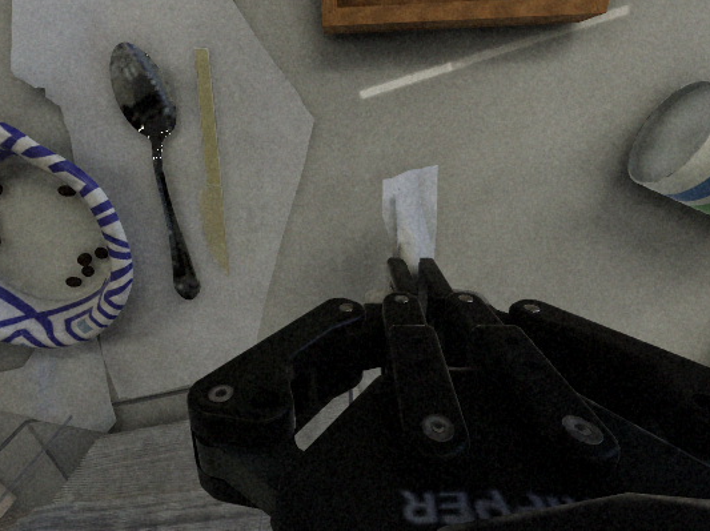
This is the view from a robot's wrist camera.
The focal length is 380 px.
How far apart sideways are the gripper tips and the blue patterned paper plate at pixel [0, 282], and in what direction? Reply in plain English. -> Should be 0.283 metres left.
How far off is the wooden tray wall at pixel [442, 12] from the fingertips in each gripper direction? Reply in plain English. -> 0.024 metres right, 0.117 metres up and 0.084 metres forward, gripper frame.
How much does the wrist need to advance for the fingertips to be even with the blue patterned paper plate? Reply in plain English. -> 0.101 metres more.
If the end effector should aim straight at the plastic knife, what in-plane move is needed? Reply in plain English. -> 0.114 metres left and 0.044 metres up to line up with the plastic knife.
Along the gripper's pointing direction, would the plastic knife lie beyond a 0.05 metres advance? -> Yes.
From what the wrist cam shows, up or down to be dead-on the blue patterned paper plate? Reply in plain English. -> Down, in its own frame.
